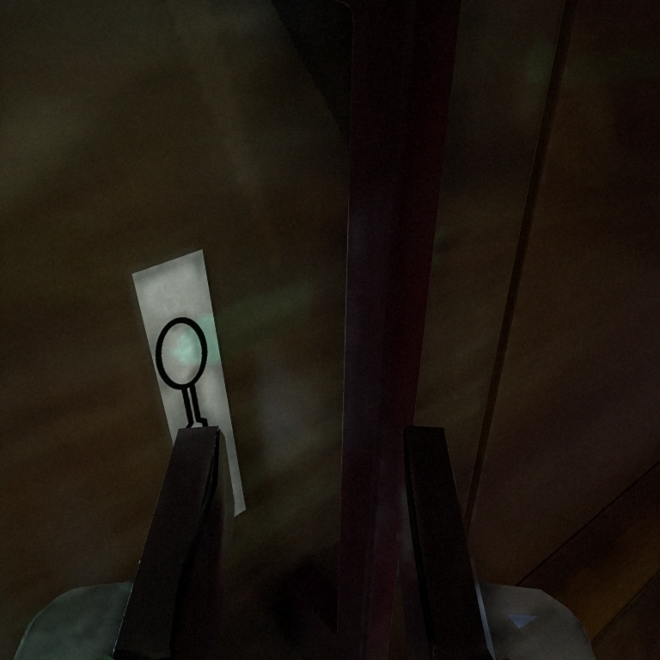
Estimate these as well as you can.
Input: Judging from the image, how far is pixel column 599, row 301 from pixel column 256, row 182, in centimetres? Round it.
Output: 16 cm.
Input: In this picture, how far from the camera is pixel column 625, row 211, in centimetres? Round it.
Output: 21 cm.
Input: Is pixel column 599, row 301 nearer to the camera than pixel column 234, row 97, or the other way round?
Output: Pixel column 234, row 97.
Input: How far into the scene is pixel column 46, row 503, counting from the camera, in centimetres? Round it.
Output: 12 cm.
Input: Depth-wise, pixel column 256, row 182 or pixel column 475, row 178: which comes first?
Output: Pixel column 256, row 182.
Input: What distance is pixel column 103, row 452 from the camera at, in centimetres? Round it.
Output: 12 cm.
Input: Find the distance between pixel column 625, row 211 and pixel column 234, row 97. I need it in centimetres. Round it.
Output: 16 cm.
